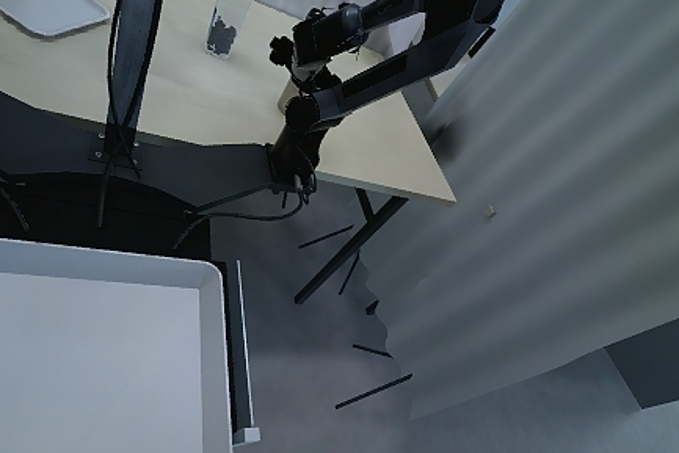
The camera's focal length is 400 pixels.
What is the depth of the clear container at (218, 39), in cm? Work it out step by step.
Actual span ≈ 6.4 cm
Edges: (212, 17), (239, 28)
Apparent span = sqrt((239 - 212)^2 + (28 - 17)^2) = 29 px
Depth = focal length * actual span / apparent span = 400 * 6.4 / 29 = 88.3 cm
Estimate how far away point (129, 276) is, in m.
0.53
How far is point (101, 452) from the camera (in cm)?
41.5
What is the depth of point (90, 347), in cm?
46.7
